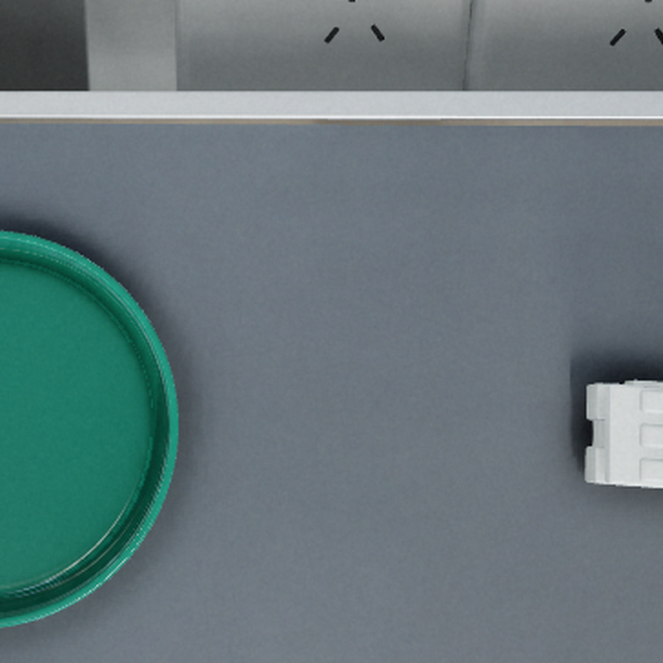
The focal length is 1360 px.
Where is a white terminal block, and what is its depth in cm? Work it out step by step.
Pixel: (652, 432)
Endpoints: (648, 486), (650, 380)
Apparent span = √((650 − 648)² + (486 − 380)²) = 106 px
Real span ≈ 2.4 cm
Depth = focal length × real span ÷ apparent span = 1360 × 2.4 ÷ 106 = 30.8 cm
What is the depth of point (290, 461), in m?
0.321
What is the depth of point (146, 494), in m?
0.320
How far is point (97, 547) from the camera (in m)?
0.316
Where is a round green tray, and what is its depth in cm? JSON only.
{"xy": [17, 367], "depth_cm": 32.4}
